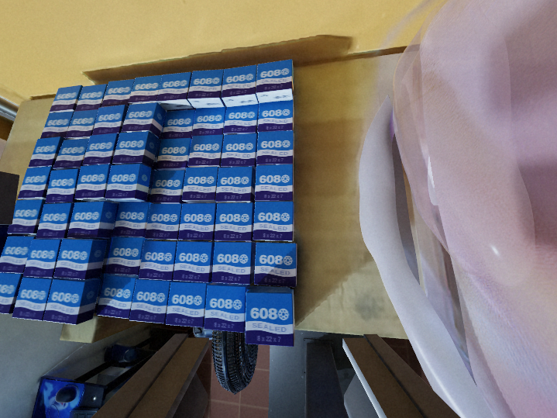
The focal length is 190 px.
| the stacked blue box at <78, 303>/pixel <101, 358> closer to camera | The stacked blue box at <78, 303> |
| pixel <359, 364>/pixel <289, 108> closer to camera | Pixel <359, 364> |
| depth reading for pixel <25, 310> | 0.176m |
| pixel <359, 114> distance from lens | 0.196m |
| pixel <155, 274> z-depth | 0.181m |
